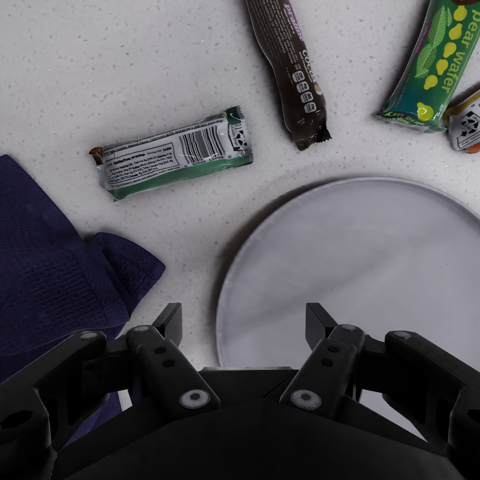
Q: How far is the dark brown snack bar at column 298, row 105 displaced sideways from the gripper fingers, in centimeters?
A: 4.3 centimeters to the right
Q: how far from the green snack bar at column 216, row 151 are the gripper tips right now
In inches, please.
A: 5.1 inches
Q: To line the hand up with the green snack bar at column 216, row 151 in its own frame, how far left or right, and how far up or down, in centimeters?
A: 2.1 centimeters to the left, 10.8 centimeters up
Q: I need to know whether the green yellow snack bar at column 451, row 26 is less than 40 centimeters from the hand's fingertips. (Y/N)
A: Y
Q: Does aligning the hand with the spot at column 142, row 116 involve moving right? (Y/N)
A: N
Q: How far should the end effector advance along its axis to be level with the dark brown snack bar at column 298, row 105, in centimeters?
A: 6.8 centimeters
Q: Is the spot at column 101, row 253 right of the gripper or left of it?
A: Left
